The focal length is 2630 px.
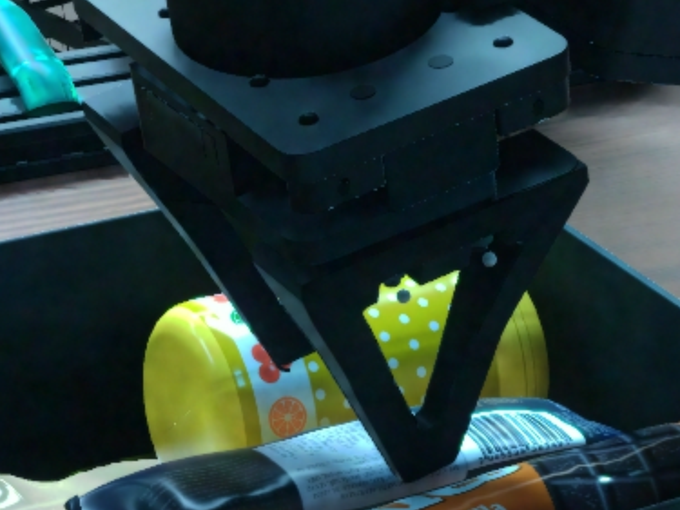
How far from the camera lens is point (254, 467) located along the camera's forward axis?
22.76 inches

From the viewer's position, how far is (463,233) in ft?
1.72

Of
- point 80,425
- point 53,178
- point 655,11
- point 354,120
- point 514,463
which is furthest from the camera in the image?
point 53,178

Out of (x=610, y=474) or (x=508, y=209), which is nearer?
(x=508, y=209)

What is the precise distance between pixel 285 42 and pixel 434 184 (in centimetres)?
4.0

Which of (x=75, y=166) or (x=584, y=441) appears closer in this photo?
(x=584, y=441)

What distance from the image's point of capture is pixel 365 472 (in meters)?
0.58

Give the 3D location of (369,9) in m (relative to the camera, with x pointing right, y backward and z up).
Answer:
(0.006, -0.514, 0.048)

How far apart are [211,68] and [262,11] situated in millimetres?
21

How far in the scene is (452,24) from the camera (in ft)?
1.74

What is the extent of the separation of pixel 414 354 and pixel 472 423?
0.05 m

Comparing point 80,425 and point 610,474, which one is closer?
point 610,474

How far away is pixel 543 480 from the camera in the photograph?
1.829 ft

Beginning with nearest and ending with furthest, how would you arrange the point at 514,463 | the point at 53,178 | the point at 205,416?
the point at 514,463
the point at 205,416
the point at 53,178

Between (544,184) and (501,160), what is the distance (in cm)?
1.3

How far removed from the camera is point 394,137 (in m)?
0.50

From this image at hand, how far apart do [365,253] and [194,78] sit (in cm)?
4.9

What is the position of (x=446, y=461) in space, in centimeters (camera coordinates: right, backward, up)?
(2.3, -57.3, -4.5)

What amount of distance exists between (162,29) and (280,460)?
0.333 ft

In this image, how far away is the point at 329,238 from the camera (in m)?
0.51

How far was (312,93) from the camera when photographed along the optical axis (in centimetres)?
51.2

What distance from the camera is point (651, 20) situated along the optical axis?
552mm

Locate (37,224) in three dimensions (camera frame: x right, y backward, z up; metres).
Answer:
(-0.097, -0.847, 0.010)
